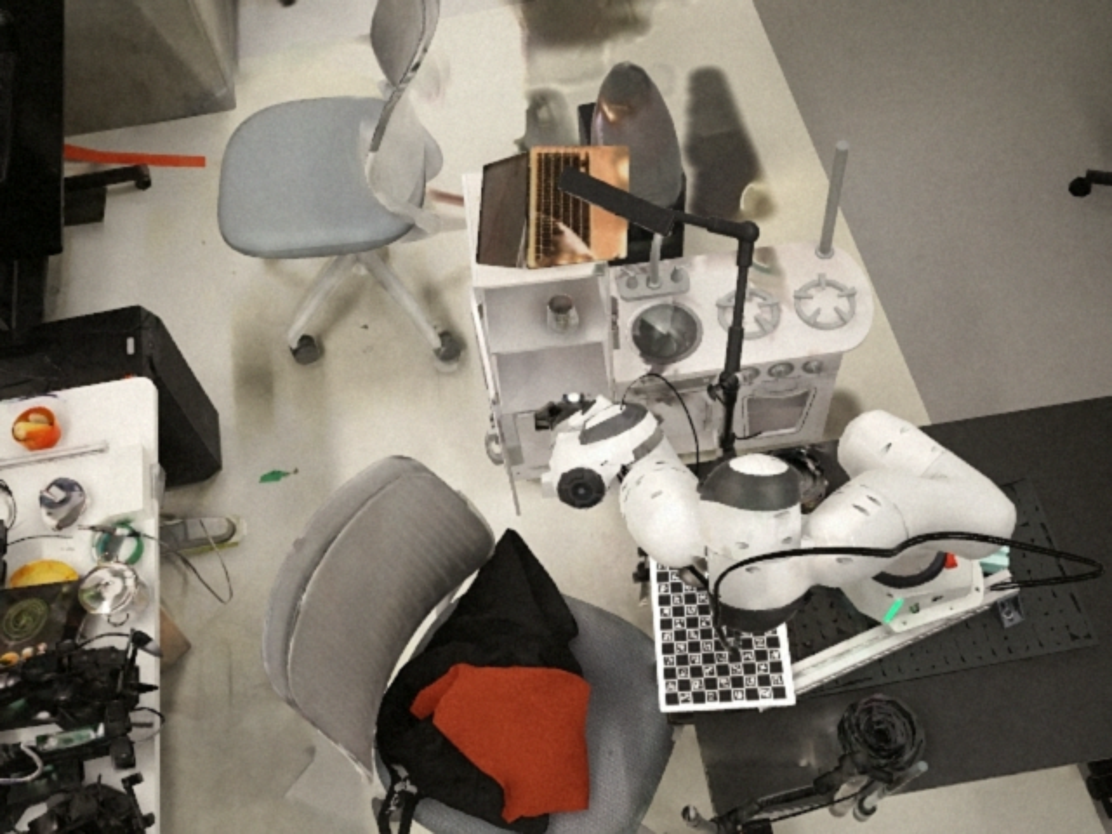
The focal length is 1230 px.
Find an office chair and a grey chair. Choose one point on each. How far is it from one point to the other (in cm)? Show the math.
Office chair: pixel (268, 204), depth ≈ 288.4 cm
Grey chair: pixel (428, 541), depth ≈ 207.2 cm
Offset in the image plane ≈ 84.3 cm
Depth offset = 288.4 - 207.2 = 81.2 cm
Straight-line distance = √(offset in the image plane² + depth offset²) = √(84.3² + 81.2²) = 117.0 cm
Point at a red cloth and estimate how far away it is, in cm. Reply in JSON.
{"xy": [546, 739], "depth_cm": 206.1}
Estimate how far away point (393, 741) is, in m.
2.07
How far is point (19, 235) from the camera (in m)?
2.62
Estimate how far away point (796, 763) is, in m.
1.89
